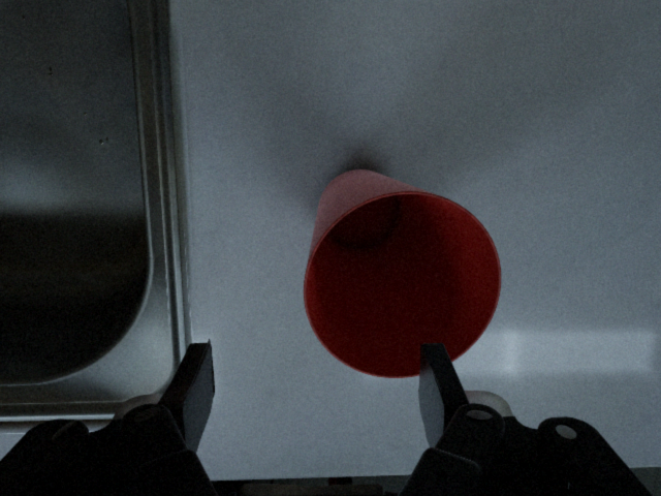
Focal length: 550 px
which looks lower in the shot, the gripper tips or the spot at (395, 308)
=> The gripper tips are lower in the shot.
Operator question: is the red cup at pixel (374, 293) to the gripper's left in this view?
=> no
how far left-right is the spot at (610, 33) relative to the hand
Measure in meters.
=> Roughly 0.194 meters right.
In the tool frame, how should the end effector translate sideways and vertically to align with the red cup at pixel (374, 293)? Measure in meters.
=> You'd move 0.031 meters right and 0.035 meters down.
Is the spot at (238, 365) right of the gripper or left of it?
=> Looks like left.
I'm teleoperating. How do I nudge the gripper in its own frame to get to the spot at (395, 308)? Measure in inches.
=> Move the gripper 1.6 inches right, 1.4 inches down and 4.7 inches forward.
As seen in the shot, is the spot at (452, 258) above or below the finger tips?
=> In the shot, the spot at (452, 258) is above the finger tips.
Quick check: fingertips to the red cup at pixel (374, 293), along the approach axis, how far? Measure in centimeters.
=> About 13.9 centimeters along the axis.
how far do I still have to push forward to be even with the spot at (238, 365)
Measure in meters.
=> About 0.205 meters along the axis.
